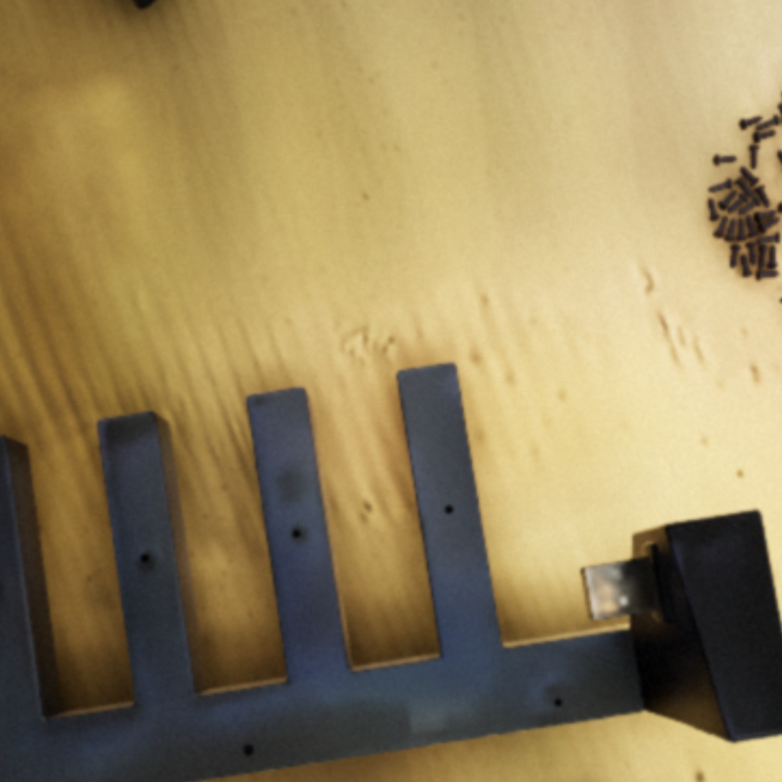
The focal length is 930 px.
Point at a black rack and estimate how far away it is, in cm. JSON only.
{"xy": [698, 596], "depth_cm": 19.1}
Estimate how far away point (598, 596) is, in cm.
20.3
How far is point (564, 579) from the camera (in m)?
0.262
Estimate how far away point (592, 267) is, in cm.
25.9
